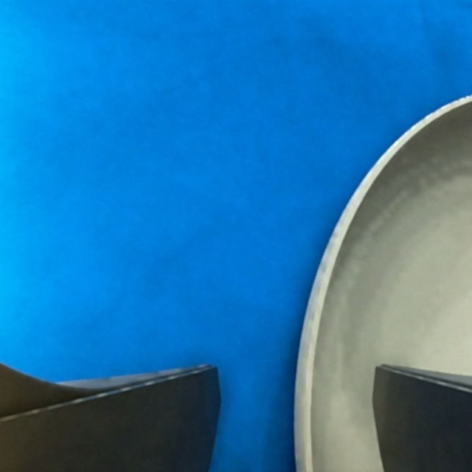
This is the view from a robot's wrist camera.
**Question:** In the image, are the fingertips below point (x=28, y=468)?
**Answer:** No.

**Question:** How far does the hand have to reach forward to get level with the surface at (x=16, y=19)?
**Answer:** 2.0 inches forward.

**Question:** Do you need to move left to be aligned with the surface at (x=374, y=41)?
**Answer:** no

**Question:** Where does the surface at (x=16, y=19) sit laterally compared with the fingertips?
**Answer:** I'd say 2.7 inches left.

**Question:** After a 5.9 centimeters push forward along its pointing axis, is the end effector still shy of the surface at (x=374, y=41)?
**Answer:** yes

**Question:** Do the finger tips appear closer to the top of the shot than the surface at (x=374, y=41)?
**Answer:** No.

